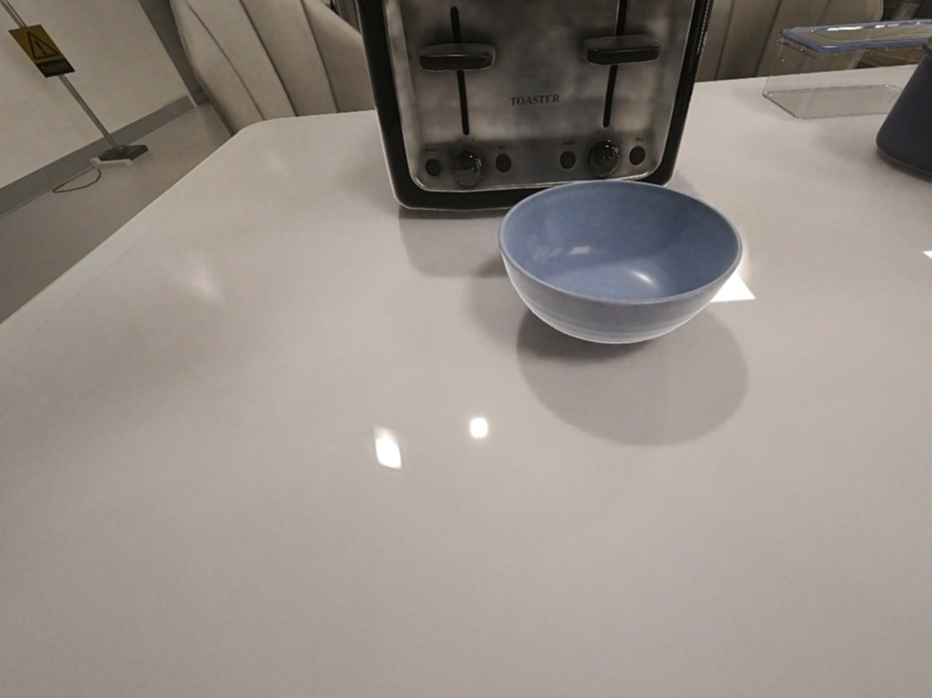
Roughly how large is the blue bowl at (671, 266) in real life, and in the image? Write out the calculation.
Physical size ~ 12.2 cm
Edge pixels: (503, 261), (739, 261)
Size in the image = 739 - 503 = 236 px
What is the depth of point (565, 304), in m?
0.182
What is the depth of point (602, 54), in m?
0.249
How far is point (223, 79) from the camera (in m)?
0.923
